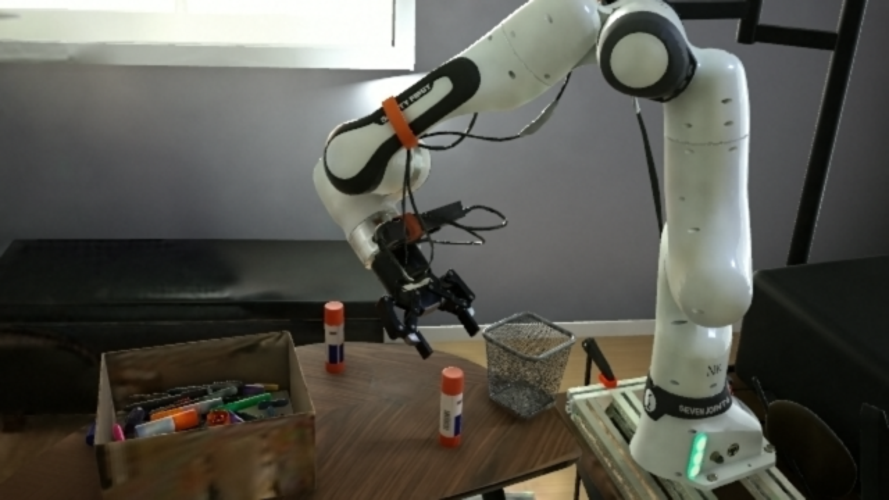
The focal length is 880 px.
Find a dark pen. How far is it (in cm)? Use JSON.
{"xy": [165, 402], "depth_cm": 111.5}
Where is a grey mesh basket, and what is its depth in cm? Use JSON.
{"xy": [521, 400], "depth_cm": 116.5}
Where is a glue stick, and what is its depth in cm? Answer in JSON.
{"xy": [338, 340], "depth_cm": 125.0}
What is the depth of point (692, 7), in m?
1.521
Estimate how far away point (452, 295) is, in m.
1.287
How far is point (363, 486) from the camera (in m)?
1.048
